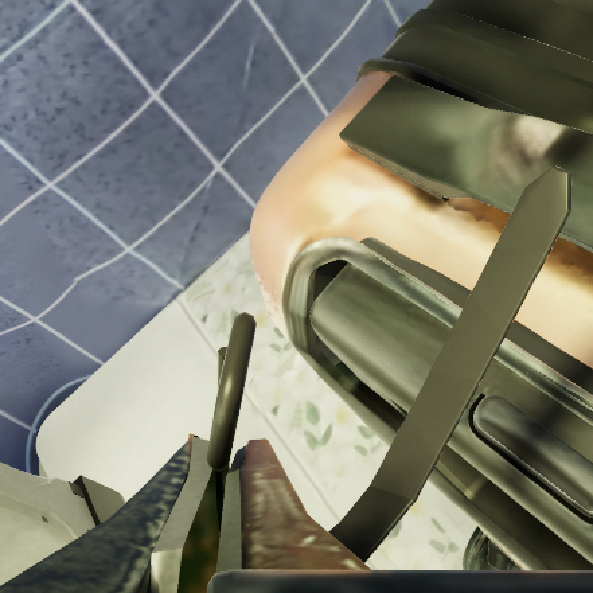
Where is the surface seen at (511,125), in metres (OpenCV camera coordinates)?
(0.055, -0.044, 0.232)

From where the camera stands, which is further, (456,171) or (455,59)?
(455,59)

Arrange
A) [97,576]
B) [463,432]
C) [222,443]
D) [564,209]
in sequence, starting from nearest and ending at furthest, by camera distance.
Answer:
1. [97,576]
2. [222,443]
3. [564,209]
4. [463,432]

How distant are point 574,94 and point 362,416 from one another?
118 mm

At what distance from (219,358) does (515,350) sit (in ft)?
0.414

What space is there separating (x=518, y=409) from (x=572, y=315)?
27mm

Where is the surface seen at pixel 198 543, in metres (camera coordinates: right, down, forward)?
(-0.010, 0.025, 0.093)

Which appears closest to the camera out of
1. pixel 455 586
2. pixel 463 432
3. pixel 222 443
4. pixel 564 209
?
pixel 455 586

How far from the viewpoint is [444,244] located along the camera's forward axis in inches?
9.65

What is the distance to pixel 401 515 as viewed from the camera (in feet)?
0.538

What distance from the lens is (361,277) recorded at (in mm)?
251

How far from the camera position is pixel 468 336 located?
0.525 ft

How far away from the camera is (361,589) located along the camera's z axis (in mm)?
20

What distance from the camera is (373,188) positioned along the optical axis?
0.266 meters

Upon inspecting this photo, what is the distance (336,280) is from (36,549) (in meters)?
0.331

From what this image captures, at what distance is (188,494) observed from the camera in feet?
0.325

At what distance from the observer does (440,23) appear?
0.284 meters

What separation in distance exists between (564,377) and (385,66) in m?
0.126

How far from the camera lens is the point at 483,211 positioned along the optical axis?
244 millimetres

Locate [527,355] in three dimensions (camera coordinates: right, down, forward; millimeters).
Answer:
(54, 14, 214)

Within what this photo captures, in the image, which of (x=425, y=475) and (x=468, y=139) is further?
(x=468, y=139)

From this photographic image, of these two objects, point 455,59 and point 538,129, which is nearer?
point 538,129
